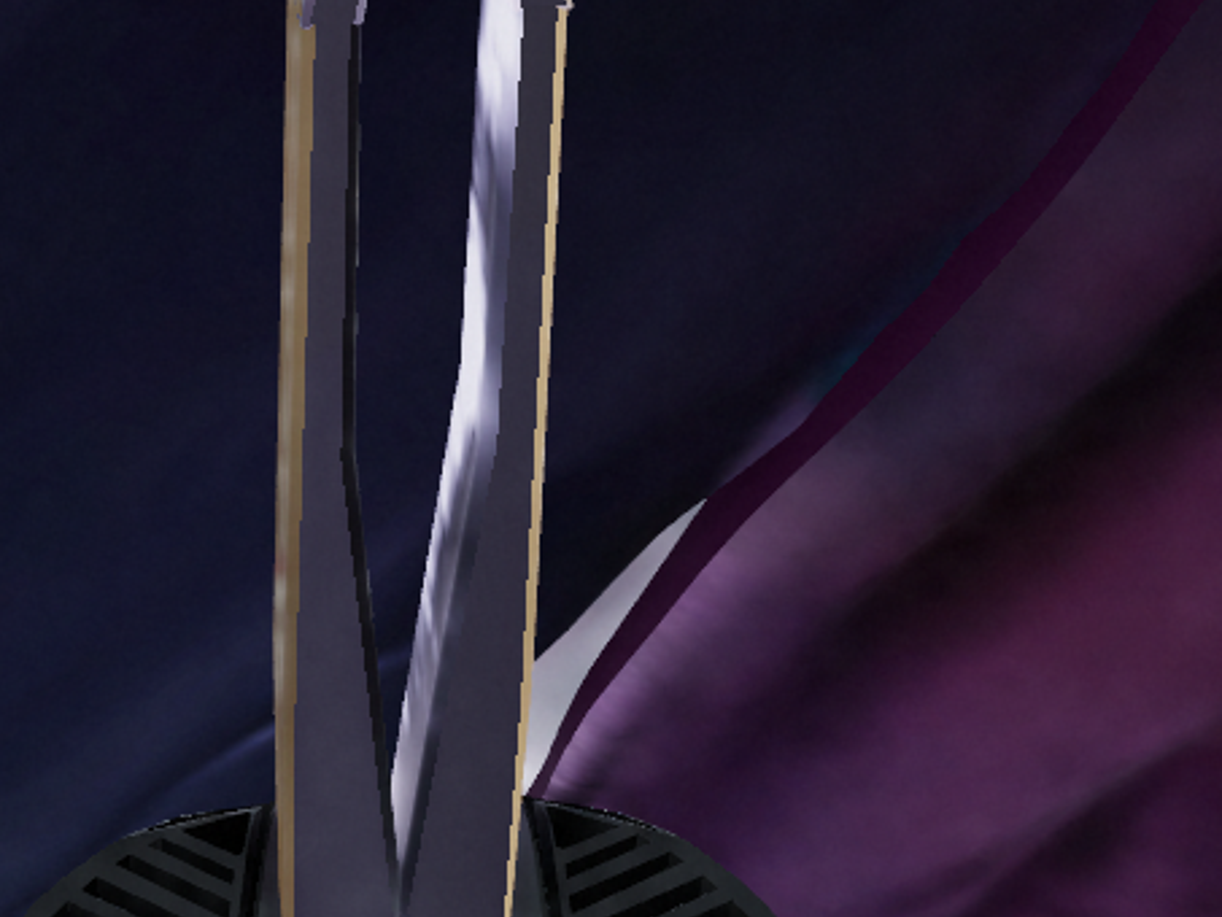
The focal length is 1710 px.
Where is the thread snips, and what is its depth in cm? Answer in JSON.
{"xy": [384, 902], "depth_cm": 11.6}
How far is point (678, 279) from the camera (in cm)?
24.8
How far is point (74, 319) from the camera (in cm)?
24.1
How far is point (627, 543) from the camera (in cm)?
28.6
